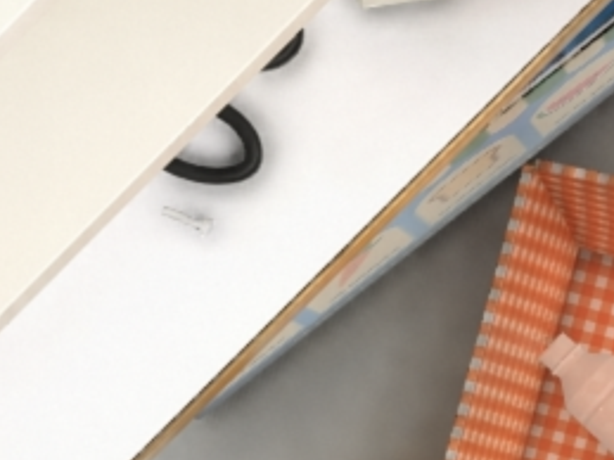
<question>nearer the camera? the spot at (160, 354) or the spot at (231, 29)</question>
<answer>The spot at (231, 29) sits closer.</answer>
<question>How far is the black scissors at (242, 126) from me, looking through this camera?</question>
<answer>Depth: 5.2 feet.</answer>
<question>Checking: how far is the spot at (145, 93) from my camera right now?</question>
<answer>4.2 feet, roughly.</answer>
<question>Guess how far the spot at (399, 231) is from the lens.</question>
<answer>Looks like 6.7 feet.</answer>
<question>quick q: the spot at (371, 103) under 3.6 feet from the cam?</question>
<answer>no</answer>
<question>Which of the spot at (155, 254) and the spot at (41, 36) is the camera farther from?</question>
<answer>the spot at (155, 254)</answer>
